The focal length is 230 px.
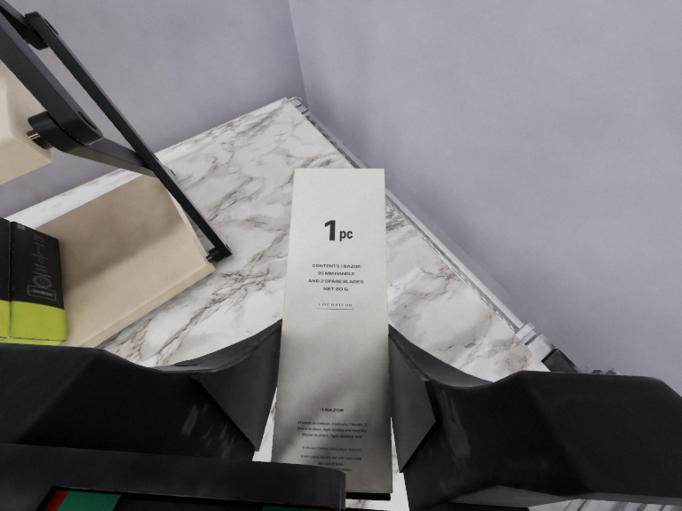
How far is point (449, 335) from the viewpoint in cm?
29.5

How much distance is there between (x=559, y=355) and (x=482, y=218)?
7.89 inches

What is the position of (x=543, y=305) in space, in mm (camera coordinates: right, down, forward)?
(277, 69, 309)

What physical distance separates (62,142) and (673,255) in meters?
0.47

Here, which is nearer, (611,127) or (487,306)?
(611,127)

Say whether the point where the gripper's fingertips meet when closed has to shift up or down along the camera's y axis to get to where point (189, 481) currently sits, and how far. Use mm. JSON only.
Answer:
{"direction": "up", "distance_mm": 16}

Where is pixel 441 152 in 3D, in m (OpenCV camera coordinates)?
(0.140, -0.144, 0.314)

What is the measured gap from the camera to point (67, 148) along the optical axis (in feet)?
0.54

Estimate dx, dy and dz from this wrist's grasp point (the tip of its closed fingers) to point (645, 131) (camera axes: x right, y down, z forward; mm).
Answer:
(216, -126, 18)

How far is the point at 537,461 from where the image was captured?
2.9 cm

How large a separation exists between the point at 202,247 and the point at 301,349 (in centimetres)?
31.8

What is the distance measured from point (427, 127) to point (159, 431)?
14.77 inches

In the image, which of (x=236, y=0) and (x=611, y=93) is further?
(x=236, y=0)

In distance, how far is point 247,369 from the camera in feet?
0.27

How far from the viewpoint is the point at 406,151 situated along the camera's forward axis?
0.37m

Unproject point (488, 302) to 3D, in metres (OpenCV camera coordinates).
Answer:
(0.218, 0.070, 0.332)

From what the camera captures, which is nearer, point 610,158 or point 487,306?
point 610,158

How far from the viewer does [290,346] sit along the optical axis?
115mm

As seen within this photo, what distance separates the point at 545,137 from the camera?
0.21 m

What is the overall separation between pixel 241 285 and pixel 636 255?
17.19 inches

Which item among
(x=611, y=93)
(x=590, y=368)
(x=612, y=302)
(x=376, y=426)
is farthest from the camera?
(x=590, y=368)

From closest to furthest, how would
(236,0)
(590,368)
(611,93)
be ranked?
(611,93), (590,368), (236,0)

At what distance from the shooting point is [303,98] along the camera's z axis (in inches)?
22.71

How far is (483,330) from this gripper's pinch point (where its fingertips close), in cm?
25.2

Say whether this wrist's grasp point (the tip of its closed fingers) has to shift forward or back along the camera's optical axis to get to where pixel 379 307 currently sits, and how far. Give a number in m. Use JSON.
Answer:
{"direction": "back", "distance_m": 0.021}

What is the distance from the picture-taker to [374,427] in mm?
106

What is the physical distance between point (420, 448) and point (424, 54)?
14.07 inches
